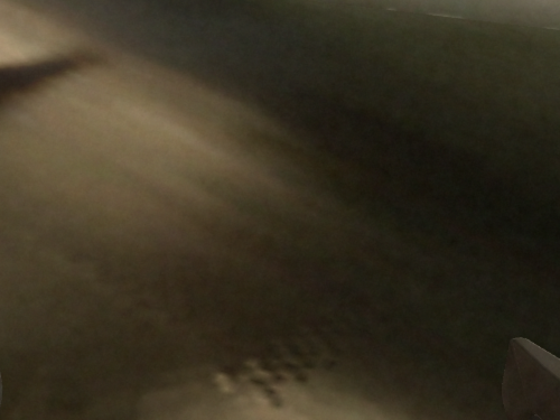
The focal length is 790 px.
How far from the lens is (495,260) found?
0.289 meters

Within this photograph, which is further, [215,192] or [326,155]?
[326,155]

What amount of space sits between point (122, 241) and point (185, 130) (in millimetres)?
100

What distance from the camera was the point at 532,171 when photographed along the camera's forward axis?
0.351m

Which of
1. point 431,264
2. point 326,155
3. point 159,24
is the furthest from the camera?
point 159,24

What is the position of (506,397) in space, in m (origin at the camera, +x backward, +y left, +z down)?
(-0.161, -0.044, 0.036)

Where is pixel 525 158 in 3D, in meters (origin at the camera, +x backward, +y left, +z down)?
(-0.363, -0.111, -0.024)

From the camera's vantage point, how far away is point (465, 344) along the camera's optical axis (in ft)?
0.813

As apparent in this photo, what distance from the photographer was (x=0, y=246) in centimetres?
28.2

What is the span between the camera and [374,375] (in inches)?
9.21

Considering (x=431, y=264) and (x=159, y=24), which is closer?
(x=431, y=264)

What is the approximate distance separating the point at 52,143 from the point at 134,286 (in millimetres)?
121

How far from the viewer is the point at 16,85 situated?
41.8 centimetres

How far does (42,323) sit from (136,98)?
18.7 centimetres

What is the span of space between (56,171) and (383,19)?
0.299 meters

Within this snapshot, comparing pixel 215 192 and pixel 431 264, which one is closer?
pixel 431 264

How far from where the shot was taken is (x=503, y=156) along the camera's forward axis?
364 millimetres

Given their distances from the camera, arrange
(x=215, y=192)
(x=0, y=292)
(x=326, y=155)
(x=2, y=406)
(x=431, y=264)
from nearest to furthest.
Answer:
(x=2, y=406)
(x=0, y=292)
(x=431, y=264)
(x=215, y=192)
(x=326, y=155)

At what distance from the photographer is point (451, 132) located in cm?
38.5

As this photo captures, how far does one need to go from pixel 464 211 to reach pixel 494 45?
0.226m

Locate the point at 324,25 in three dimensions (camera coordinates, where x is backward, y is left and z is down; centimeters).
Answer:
(-53.4, -3.0, -12.7)

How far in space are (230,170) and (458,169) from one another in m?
0.100

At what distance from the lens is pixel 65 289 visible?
0.861ft
